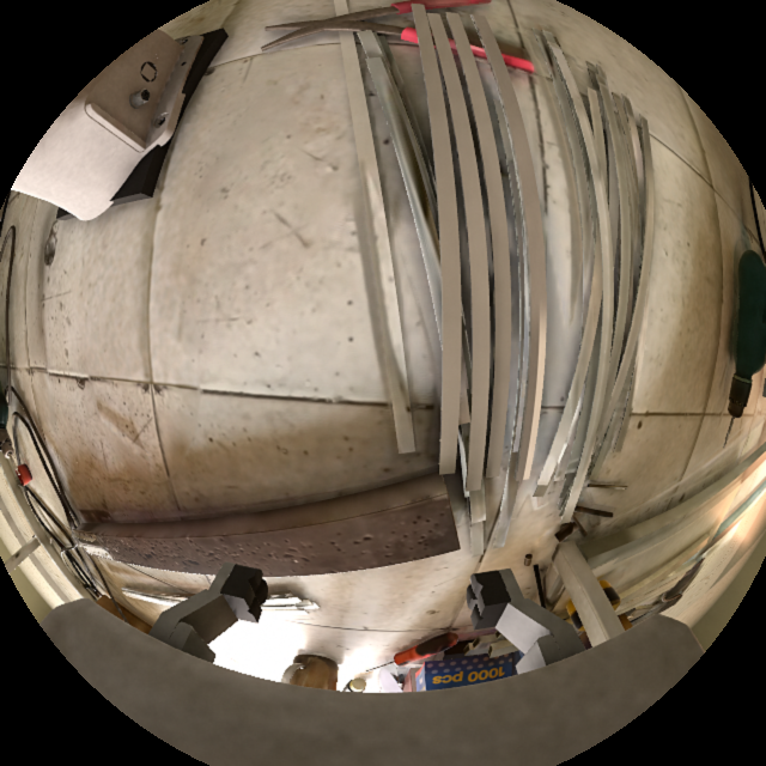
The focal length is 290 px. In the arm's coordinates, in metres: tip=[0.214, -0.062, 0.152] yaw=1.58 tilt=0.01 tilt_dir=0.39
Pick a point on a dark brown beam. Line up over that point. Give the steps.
Dark brown beam: at (357, 536)
Going straight down, the gripper lands at: (372, 448)
Gap right in the image: about -0.012 m
Gap up in the image: about -0.058 m
Image right, in the arm's axes = (cos(yaw), sin(yaw)) = (cos(1.58), sin(1.58)) = (-0.009, 1.000)
Image up, in the arm's axes = (-sin(yaw), cos(yaw)) = (-1.000, -0.009)
Move = gap right * image right + gap up * image up = -0.012 * (-0.009, 1.000) + (-0.058) * (-1.000, -0.009) = (0.058, -0.011) m
Goal = tip + move = (0.214, -0.062) + (0.058, -0.011) = (0.272, -0.073) m
Distance to move = sqrt(0.058^2 + (-0.011)^2) = 0.059 m
Lined up before the move (within 0.02 m)? 0.059 >= 0.02, so no
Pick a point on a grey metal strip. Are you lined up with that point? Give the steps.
Grey metal strip: at (493, 450)
Going straight down, the gripper lands at: (372, 448)
Gap right in the image: about 0.090 m
Gap up in the image: about -0.003 m
Image right, in the arm's axes = (cos(yaw), sin(yaw)) = (cos(1.58), sin(1.58)) = (-0.009, 1.000)
Image up, in the arm's axes = (-sin(yaw), cos(yaw)) = (-1.000, -0.009)
Move = gap right * image right + gap up * image up = 0.090 * (-0.009, 1.000) + (-0.003) * (-1.000, -0.009) = (0.002, 0.090) m
Goal = tip + move = (0.214, -0.062) + (0.002, 0.090) = (0.216, 0.028) m
Distance to move = sqrt(0.002^2 + 0.090^2) = 0.090 m
Lined up (within 0.02 m)? 0.090 >= 0.02, so no
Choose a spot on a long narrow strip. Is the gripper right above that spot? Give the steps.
Long narrow strip: at (576, 449)
Going straight down, the gripper lands at: (372, 448)
Gap right in the image: about 0.166 m
Gap up in the image: about -0.006 m
Image right, in the arm's axes = (cos(yaw), sin(yaw)) = (cos(1.58), sin(1.58)) = (-0.009, 1.000)
Image up, in the arm's axes = (-sin(yaw), cos(yaw)) = (-1.000, -0.009)
Move = gap right * image right + gap up * image up = 0.166 * (-0.009, 1.000) + (-0.006) * (-1.000, -0.009) = (0.005, 0.166) m
Goal = tip + move = (0.214, -0.062) + (0.005, 0.166) = (0.219, 0.104) m
Distance to move = sqrt(0.005^2 + 0.166^2) = 0.166 m
Lined up (within 0.02 m)? 0.166 >= 0.02, so no
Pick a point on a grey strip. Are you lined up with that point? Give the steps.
Grey strip: at (426, 223)
Going straight down, the gripper lands at: (372, 448)
Gap right in the image: about 0.033 m
Gap up in the image: about 0.150 m
Image right, in the arm's axes = (cos(yaw), sin(yaw)) = (cos(1.58), sin(1.58)) = (-0.009, 1.000)
Image up, in the arm's axes = (-sin(yaw), cos(yaw)) = (-1.000, -0.009)
Move = gap right * image right + gap up * image up = 0.033 * (-0.009, 1.000) + 0.150 * (-1.000, -0.009) = (-0.150, 0.032) m
Goal = tip + move = (0.214, -0.062) + (-0.150, 0.032) = (0.064, -0.030) m
Distance to move = sqrt((-0.150)^2 + 0.032^2) = 0.153 m
Lined up (within 0.02 m)? 0.153 >= 0.02, so no
